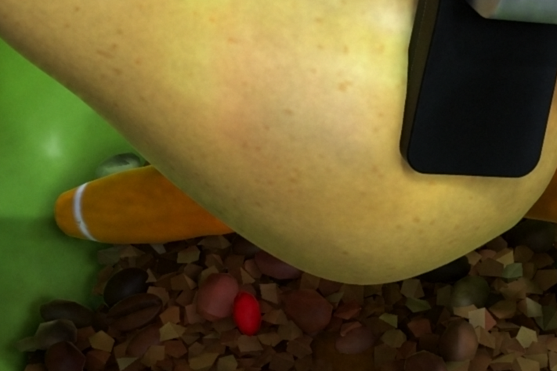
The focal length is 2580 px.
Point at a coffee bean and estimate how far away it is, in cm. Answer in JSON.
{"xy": [136, 314], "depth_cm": 49.4}
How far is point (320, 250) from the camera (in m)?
0.383
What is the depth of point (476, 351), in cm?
48.4
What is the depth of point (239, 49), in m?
0.369
